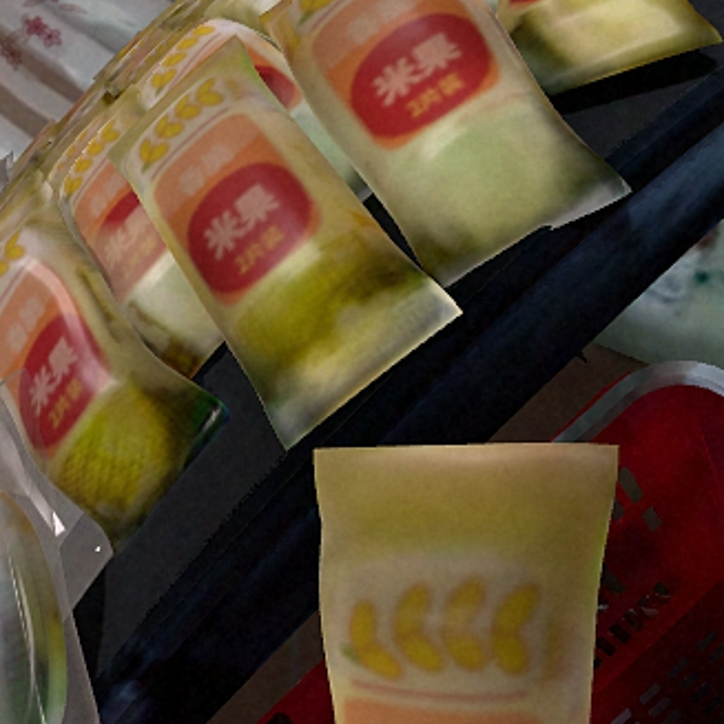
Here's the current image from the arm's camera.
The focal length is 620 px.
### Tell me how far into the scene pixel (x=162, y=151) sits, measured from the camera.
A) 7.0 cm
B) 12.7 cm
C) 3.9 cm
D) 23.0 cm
B)

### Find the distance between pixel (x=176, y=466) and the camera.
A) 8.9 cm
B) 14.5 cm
B)

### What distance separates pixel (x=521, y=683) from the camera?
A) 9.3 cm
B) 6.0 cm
B)

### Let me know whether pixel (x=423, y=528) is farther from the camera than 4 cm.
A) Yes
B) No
A)

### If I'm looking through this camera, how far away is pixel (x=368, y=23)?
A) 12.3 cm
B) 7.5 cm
A)

